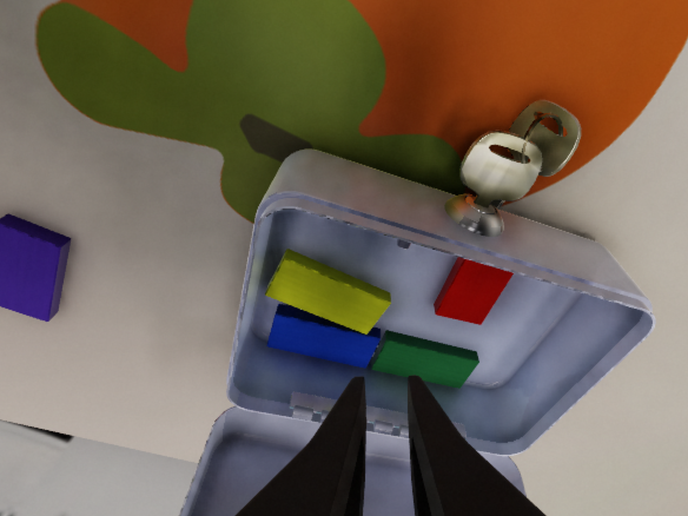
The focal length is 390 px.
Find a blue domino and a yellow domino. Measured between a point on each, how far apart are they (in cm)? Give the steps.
Blue domino: at (321, 339), depth ≈ 16.3 cm
Yellow domino: at (298, 277), depth ≈ 14.4 cm
Difference across the image ≈ 2.8 cm
Depth difference = 16.3 − 14.4 = 1.9 cm
Total distance = √(difference across the image² + depth difference²) = √(2.8² + 1.9²) = 3.4 cm
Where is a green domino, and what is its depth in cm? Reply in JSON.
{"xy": [434, 369], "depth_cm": 17.6}
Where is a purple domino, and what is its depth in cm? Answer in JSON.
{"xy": [37, 264], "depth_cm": 14.4}
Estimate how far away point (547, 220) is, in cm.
14.5
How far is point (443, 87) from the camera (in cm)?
11.7
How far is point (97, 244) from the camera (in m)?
0.148
